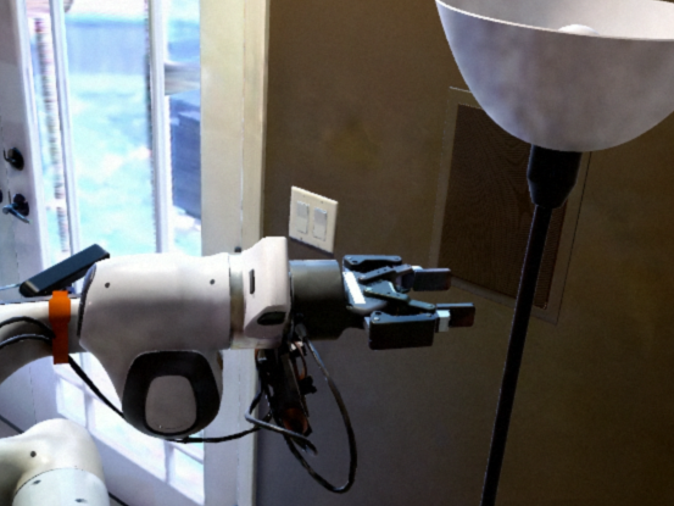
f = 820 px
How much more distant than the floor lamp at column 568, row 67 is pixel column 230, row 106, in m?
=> 1.11 m
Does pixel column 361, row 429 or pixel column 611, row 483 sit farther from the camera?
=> pixel column 361, row 429
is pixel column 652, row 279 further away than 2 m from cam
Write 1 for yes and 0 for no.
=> 0
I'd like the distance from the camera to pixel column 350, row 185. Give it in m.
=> 1.59 m
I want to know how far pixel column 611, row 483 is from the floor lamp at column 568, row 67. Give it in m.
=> 1.04 m
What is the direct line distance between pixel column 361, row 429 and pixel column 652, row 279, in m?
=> 0.75 m
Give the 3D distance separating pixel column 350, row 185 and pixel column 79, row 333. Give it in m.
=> 0.94 m
